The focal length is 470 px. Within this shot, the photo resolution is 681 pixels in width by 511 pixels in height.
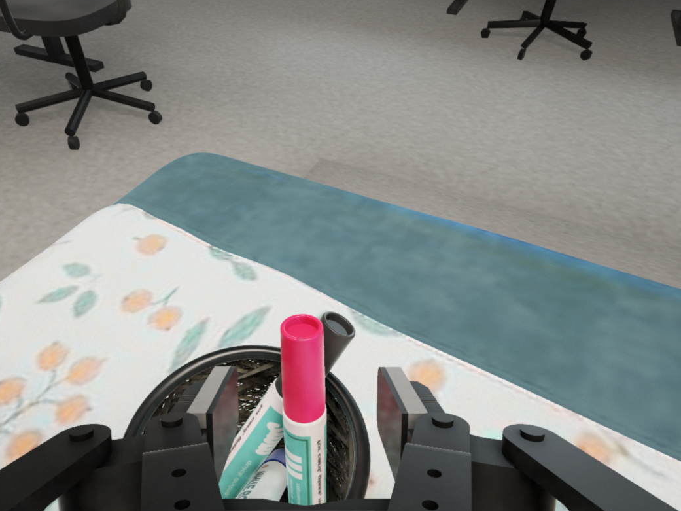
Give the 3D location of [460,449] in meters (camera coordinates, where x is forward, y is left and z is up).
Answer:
(0.098, -0.025, -0.040)

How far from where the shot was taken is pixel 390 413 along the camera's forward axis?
131 mm

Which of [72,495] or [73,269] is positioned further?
[73,269]

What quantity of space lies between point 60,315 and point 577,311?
1.217ft

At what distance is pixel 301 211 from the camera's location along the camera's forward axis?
0.422 m

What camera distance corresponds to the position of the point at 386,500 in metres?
0.084

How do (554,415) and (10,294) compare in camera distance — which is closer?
(554,415)

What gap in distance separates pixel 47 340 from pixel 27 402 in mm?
47

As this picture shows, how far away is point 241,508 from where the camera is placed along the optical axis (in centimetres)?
8.0

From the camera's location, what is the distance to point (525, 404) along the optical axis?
29.2cm

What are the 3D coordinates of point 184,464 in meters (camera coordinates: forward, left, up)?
(0.080, 0.028, -0.037)

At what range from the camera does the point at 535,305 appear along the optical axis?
35.3cm

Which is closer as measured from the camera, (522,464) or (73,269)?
(522,464)

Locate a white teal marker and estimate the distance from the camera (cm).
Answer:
(302,469), 17.4 cm

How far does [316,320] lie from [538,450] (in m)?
0.075

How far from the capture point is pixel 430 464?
0.273 ft

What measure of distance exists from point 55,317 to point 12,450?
9.8 centimetres

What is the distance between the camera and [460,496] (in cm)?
7.4
